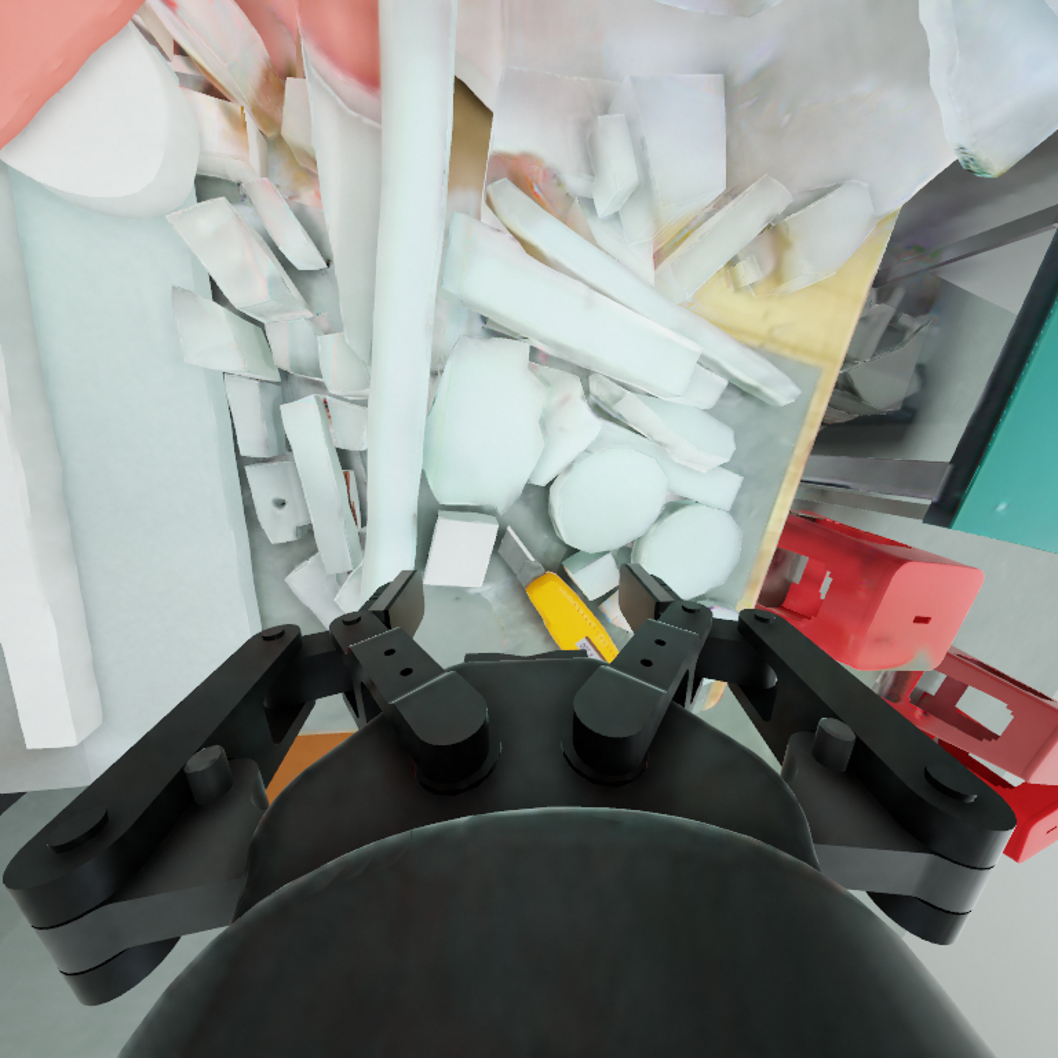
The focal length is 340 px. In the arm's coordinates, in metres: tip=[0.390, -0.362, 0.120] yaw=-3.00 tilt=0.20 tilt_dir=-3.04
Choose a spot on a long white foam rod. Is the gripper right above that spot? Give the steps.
Long white foam rod: pixel (401, 374)
Spot straight below the gripper: (495, 531)
Offset right in the image ≈ -0.045 m
Offset up in the image ≈ 0.089 m
Image right, in the arm's axes = (cos(yaw), sin(yaw)) = (cos(-3.00), sin(-3.00)) = (-0.990, -0.141)
Image up, in the arm's axes = (-sin(yaw), cos(yaw)) = (0.141, -0.990)
Move = offset right · image right + offset up · image up = -0.045 · (-0.990, -0.141) + 0.089 · (0.141, -0.990) = (0.057, -0.082) m
Target = tip + move = (0.390, -0.362) + (0.057, -0.082) = (0.447, -0.444) m
Length of the move = √(0.057² + (-0.082)²) = 0.100 m
Lined up (within 0.02 m)? 0.100 ≥ 0.02, so no
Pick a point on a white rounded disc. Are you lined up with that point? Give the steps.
White rounded disc: pixel (108, 131)
Spot straight below the gripper: (495, 531)
Offset right in the image ≈ -0.149 m
Offset up in the image ≈ 0.181 m
Image right, in the arm's axes = (cos(yaw), sin(yaw)) = (cos(-3.00), sin(-3.00)) = (-0.990, -0.141)
Image up, in the arm's axes = (-sin(yaw), cos(yaw)) = (0.141, -0.990)
Move = offset right · image right + offset up · image up = -0.149 · (-0.990, -0.141) + 0.181 · (0.141, -0.990) = (0.173, -0.158) m
Target = tip + move = (0.390, -0.362) + (0.173, -0.158) = (0.563, -0.520) m
Length of the move = √(0.173² + (-0.158)²) = 0.234 m
Lined up (within 0.02 m)? 0.234 ≥ 0.02, so no
